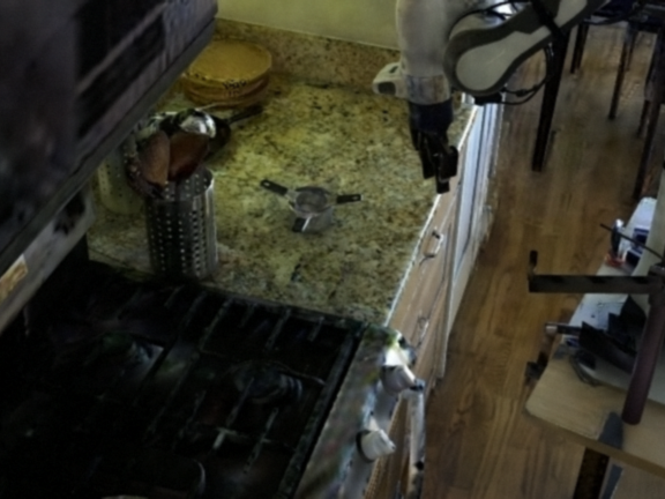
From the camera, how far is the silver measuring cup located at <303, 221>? Estimated at 1.93 m.
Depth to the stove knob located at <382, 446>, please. 1.58 m or so.
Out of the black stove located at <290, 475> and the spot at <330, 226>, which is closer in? The black stove located at <290, 475>, I think.
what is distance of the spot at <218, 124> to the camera It's about 2.23 m away.
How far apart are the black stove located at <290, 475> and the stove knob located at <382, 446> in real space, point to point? Looks like 0.15 m.
